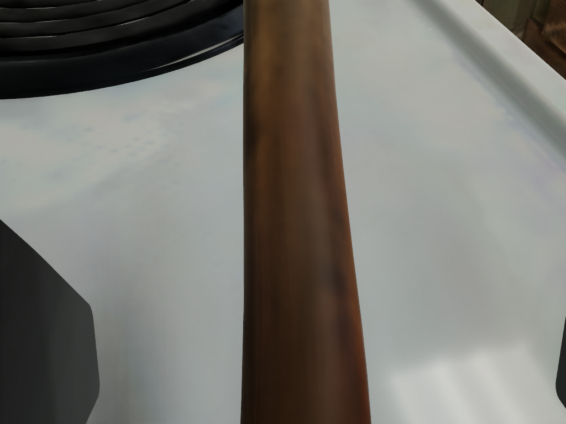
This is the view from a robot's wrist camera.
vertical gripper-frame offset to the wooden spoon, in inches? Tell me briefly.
Just 0.8 inches up.
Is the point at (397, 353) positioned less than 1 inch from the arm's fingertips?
No
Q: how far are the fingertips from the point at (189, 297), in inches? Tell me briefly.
About 3.5 inches.
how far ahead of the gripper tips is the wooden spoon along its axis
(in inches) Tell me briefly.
Something like 0.5 inches.
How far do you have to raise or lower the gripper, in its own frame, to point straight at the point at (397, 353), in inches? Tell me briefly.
You'd move 1.5 inches down.
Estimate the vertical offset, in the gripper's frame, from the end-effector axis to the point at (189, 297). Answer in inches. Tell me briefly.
Move the gripper 1.2 inches down.
